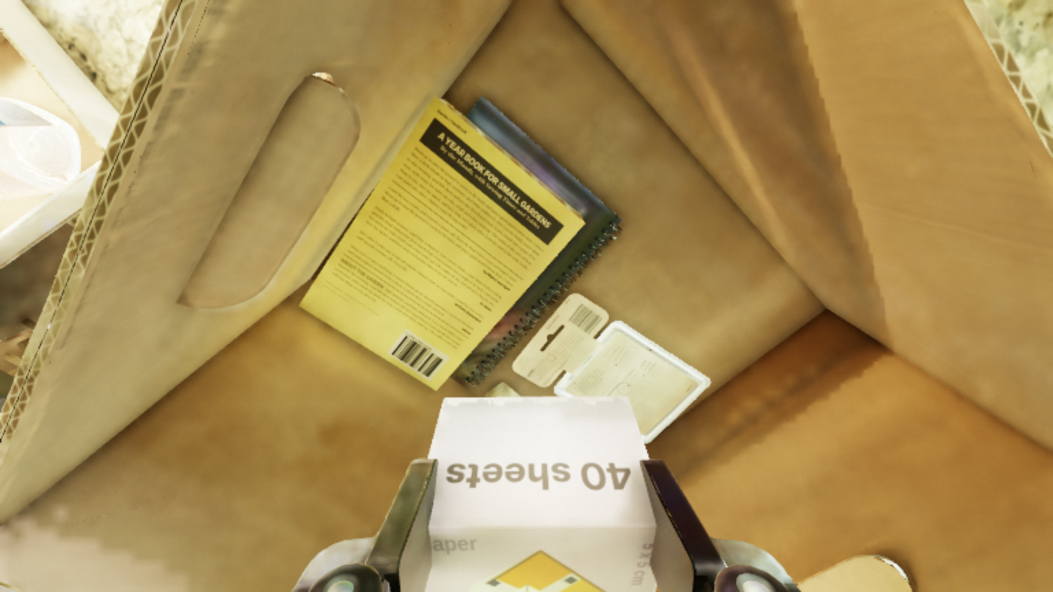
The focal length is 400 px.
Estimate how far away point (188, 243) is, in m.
0.129
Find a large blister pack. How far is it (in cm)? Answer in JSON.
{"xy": [599, 365], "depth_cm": 38.3}
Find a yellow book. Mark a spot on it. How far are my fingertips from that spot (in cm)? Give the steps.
Where the fingertips would meet: pixel (538, 479), depth ≈ 11.5 cm
Yellow book: pixel (387, 280), depth ≈ 32.6 cm
Ahead = object depth − fingertip depth = 32.6 − 11.5 = 21.1 cm
Right of the fingertips ≈ -11.6 cm
Down from the fingertips ≈ -6.5 cm
Distance = √(ahead² + right² + down²) = √(21.1² + (-11.6)² + (-6.5)²) = 24.9 cm
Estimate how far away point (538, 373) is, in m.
0.386
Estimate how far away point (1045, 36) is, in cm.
19.9
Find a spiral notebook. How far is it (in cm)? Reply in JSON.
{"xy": [587, 236], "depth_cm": 34.4}
